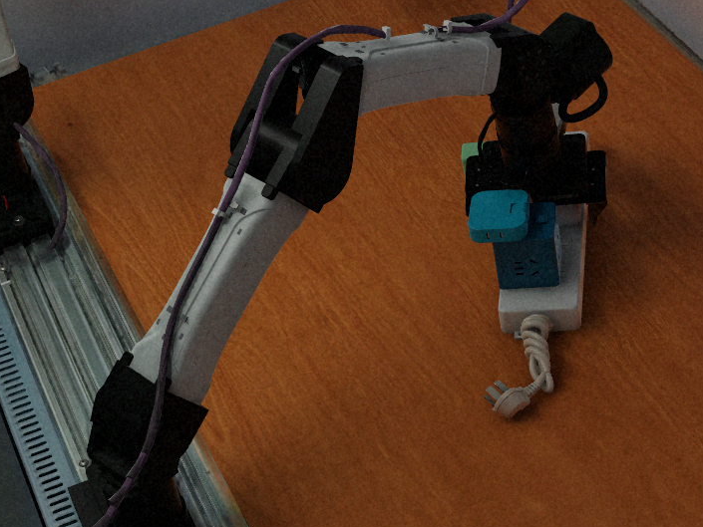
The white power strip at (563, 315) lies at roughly 1.95 m from the camera.
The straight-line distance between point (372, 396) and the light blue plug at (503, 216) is 0.21 m.
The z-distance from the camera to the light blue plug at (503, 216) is 1.95 m.
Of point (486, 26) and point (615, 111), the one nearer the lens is point (486, 26).
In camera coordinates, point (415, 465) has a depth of 1.85 m.
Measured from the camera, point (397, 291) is 2.06 m away.
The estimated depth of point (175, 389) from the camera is 1.73 m.
